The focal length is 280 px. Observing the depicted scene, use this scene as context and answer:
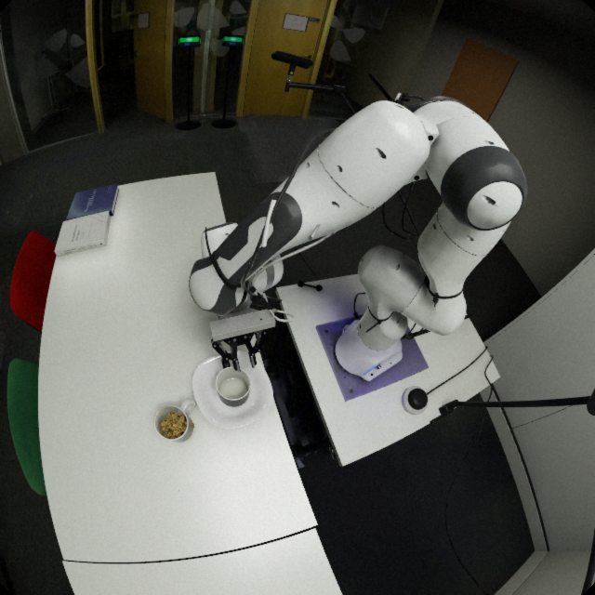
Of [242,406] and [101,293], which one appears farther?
[101,293]

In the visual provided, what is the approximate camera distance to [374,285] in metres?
0.547

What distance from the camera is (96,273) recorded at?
858 millimetres

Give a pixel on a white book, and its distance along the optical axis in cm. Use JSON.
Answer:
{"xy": [82, 232], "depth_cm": 90.0}

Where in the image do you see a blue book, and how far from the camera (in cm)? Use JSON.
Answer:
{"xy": [97, 195], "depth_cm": 103.1}

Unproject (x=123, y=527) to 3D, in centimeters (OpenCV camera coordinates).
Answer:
(-45.1, 59.6, 46.4)

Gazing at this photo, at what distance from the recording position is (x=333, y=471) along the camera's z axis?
51.08 inches

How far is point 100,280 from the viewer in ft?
2.784

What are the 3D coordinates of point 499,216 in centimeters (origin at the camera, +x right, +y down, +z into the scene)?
(20.7, -8.3, 23.2)

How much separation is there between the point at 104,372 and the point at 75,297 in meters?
0.319

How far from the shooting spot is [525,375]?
1333 millimetres

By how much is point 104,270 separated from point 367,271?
909 mm

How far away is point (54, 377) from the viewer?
0.628 meters

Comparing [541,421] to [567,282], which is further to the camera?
[541,421]

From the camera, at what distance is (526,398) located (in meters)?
1.321

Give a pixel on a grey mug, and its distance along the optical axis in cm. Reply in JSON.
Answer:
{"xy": [167, 409], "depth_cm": 61.7}

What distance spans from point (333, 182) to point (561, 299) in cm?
160.3

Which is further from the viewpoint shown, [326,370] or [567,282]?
[567,282]

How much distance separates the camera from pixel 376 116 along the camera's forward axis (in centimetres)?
24.5

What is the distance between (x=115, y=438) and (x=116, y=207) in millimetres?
963
